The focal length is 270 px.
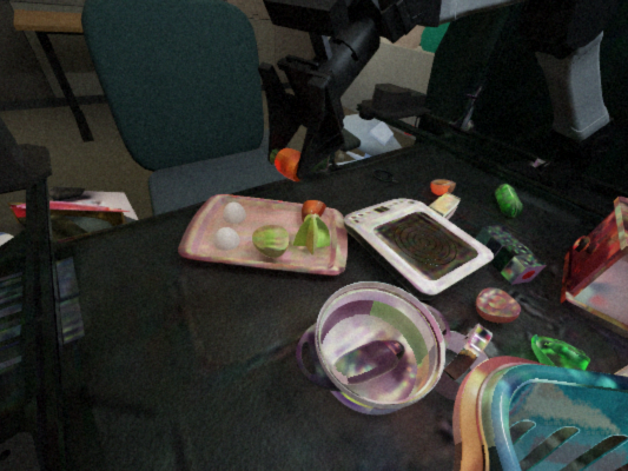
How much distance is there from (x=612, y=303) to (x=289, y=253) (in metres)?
0.42

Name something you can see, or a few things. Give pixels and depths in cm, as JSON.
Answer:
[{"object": "teal basket", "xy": [564, 393], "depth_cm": 16.3}, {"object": "orange carrot", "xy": [289, 167], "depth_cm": 36.2}, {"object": "white induction stove", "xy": [453, 257], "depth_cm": 37.1}]

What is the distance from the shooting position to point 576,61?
1.342ft

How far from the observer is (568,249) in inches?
17.83

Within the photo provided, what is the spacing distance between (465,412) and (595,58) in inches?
22.54

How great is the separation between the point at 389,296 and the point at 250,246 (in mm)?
202

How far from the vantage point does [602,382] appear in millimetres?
158

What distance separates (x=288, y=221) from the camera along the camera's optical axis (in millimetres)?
439

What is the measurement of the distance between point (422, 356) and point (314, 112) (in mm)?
290

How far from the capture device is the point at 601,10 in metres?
0.35

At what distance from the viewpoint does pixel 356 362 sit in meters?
0.25

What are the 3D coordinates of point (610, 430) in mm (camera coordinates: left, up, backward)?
(-196, -129, -179)

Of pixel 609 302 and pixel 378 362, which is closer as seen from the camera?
pixel 378 362

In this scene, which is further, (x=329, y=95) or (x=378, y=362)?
(x=329, y=95)

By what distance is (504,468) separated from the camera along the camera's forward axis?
12.4 centimetres

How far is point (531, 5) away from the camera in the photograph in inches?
15.90

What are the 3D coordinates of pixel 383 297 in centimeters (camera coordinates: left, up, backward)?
(-7.6, -6.8, -29.7)
